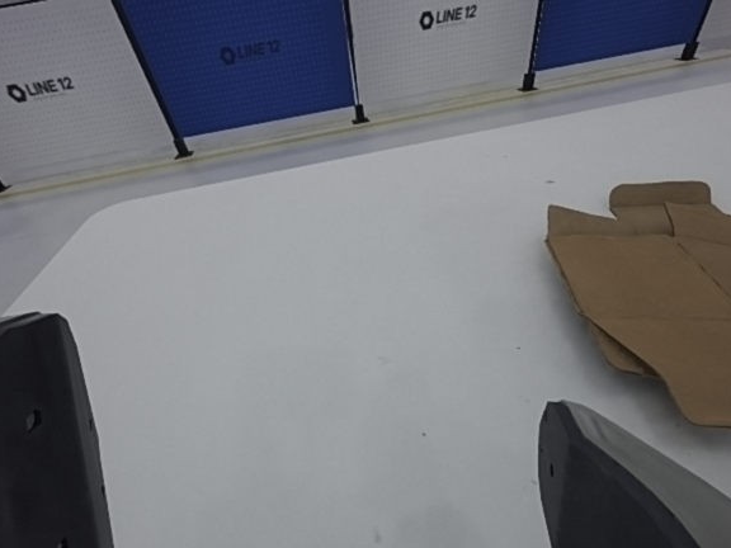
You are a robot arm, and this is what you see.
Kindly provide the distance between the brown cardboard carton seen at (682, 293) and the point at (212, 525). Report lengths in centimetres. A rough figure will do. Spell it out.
twenty-seven centimetres
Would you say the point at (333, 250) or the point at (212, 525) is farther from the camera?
the point at (333, 250)
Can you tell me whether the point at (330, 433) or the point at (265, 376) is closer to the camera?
the point at (330, 433)
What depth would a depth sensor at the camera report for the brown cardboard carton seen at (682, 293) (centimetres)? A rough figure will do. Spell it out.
twenty centimetres
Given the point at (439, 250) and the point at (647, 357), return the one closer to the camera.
the point at (647, 357)
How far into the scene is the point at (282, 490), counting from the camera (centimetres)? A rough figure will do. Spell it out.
sixteen centimetres
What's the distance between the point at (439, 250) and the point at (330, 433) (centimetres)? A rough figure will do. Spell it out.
seventeen centimetres
